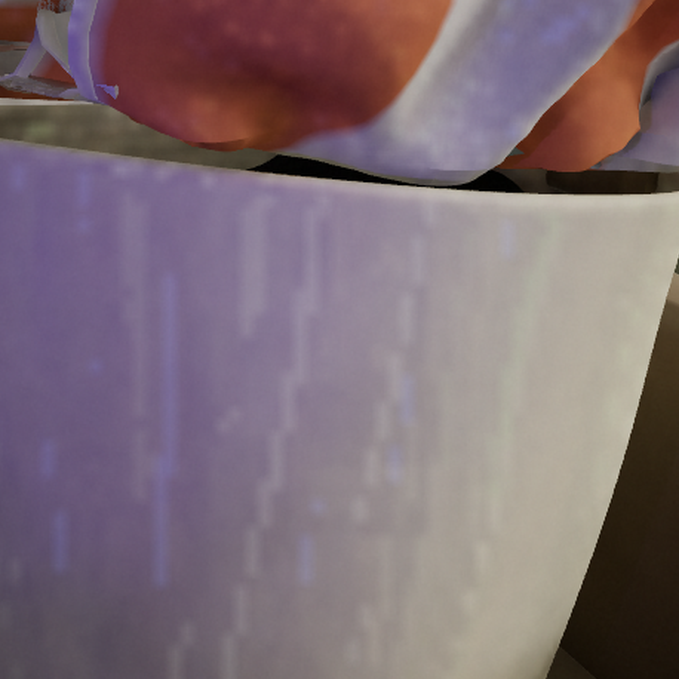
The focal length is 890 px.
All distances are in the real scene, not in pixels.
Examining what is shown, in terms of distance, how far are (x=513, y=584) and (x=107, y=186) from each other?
24.2 centimetres

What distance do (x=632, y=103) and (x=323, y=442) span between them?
7.36 inches

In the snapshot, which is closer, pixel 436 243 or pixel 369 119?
pixel 369 119

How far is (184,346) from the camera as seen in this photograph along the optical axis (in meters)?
0.30

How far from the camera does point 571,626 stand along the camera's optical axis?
0.71m

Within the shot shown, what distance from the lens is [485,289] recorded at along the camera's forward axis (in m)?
0.31

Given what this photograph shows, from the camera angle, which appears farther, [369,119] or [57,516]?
[57,516]

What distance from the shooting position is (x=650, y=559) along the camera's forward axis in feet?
2.06

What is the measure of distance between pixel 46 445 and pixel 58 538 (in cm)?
4.1

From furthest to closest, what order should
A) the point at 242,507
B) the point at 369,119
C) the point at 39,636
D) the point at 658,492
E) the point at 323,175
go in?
the point at 658,492
the point at 323,175
the point at 39,636
the point at 242,507
the point at 369,119

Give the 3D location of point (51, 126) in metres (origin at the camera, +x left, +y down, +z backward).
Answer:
(0.196, -0.144, -0.602)

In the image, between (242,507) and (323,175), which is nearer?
(242,507)

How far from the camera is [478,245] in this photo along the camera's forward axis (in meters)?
0.30

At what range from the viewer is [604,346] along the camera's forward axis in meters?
0.36

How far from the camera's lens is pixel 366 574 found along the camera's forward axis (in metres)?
0.35

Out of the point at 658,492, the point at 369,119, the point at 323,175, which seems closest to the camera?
the point at 369,119

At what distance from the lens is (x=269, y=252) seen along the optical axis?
0.29m

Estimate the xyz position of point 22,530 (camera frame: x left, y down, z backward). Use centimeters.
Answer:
(12.4, 7.4, -34.5)

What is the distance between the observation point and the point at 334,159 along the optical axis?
317mm

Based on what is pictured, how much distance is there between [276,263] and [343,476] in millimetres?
86

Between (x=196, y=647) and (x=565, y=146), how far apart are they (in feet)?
0.80

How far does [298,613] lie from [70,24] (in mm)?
228

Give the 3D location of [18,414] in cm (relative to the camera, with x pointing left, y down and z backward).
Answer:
(11.7, 2.7, -32.4)
